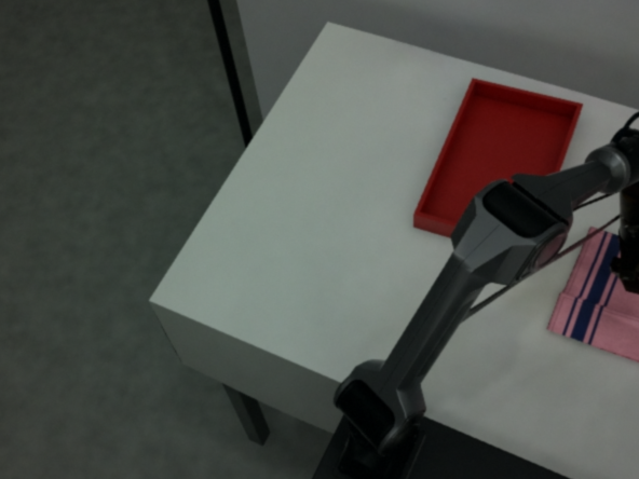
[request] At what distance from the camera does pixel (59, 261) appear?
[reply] 2.35 m
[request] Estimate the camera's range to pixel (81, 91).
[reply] 2.68 m
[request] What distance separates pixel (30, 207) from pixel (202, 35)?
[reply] 0.80 m
